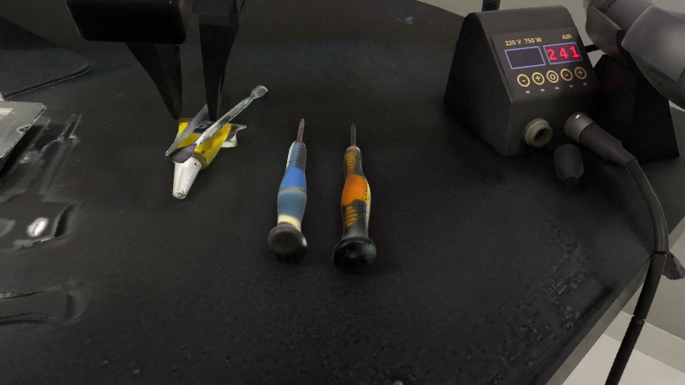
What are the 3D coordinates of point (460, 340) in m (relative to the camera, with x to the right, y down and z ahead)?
(0.050, 0.063, 0.265)

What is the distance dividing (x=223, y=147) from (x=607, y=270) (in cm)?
23.1

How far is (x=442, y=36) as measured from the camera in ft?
1.878

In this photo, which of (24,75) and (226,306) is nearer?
(226,306)

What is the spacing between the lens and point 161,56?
33.4cm

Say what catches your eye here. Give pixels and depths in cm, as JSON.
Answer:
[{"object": "black curved tube", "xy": [616, 372], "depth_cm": 34.7}, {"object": "black soldering station", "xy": [508, 63], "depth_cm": 38.3}, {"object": "blue screwdriver", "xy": [289, 233], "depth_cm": 29.0}, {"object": "grey phone screen", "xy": [20, 125], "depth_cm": 36.0}]

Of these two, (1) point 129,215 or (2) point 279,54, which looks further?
(2) point 279,54

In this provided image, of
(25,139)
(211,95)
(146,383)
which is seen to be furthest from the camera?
(25,139)

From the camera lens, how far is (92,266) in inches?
11.53

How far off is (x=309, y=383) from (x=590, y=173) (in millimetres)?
234

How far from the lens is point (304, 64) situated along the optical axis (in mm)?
503

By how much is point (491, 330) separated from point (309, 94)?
0.808 ft

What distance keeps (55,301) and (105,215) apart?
0.064m

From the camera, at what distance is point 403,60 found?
1.706 feet

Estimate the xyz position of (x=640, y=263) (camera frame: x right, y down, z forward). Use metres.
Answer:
(0.151, 0.036, 0.314)

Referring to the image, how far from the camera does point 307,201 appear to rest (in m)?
0.344

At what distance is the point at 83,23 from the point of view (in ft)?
0.772

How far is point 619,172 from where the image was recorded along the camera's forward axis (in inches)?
15.20
